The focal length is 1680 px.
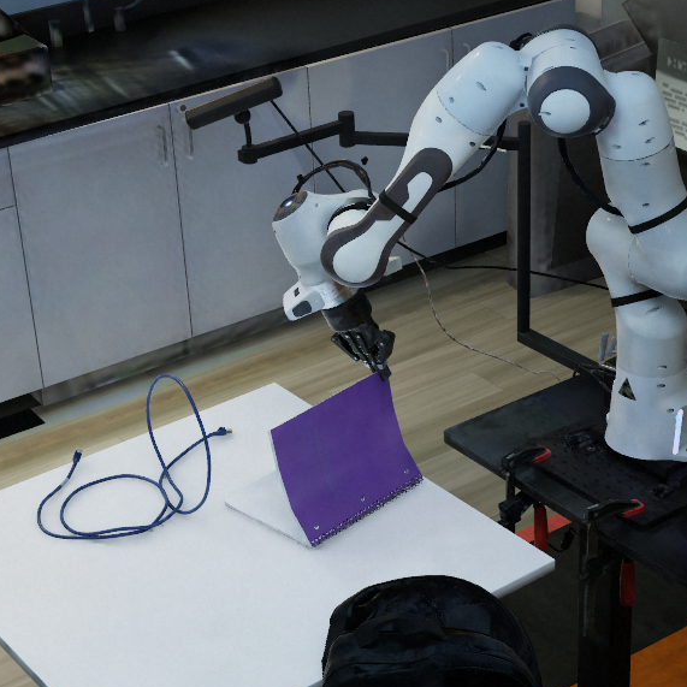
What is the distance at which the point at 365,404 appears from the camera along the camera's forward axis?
2.75 m

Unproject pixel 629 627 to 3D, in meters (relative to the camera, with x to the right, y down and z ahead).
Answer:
(0.479, 0.475, 2.818)

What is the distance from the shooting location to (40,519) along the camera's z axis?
2.74 m

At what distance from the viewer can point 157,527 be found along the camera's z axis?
2.72 m

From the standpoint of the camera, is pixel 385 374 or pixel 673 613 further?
pixel 673 613

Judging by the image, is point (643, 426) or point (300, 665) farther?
point (643, 426)

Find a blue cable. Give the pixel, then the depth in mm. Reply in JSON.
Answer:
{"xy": [155, 523], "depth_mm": 2706}

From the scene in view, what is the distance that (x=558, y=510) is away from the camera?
2675 millimetres

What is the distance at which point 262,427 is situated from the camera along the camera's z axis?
2.99 metres

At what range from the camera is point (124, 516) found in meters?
2.75

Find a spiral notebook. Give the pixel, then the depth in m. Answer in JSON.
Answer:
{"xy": [351, 434], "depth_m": 2.729}

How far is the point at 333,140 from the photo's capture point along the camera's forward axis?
4.66 meters

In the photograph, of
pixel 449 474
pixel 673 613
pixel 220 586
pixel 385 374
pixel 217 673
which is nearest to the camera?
pixel 217 673

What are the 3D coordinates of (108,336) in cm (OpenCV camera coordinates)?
(-62.7, -1.9, 447.1)

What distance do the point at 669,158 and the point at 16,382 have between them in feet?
7.68

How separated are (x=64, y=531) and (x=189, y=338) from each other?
195.3 cm

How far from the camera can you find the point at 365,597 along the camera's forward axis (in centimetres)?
242.8

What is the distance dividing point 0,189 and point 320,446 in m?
1.75

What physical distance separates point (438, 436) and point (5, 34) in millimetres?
1523
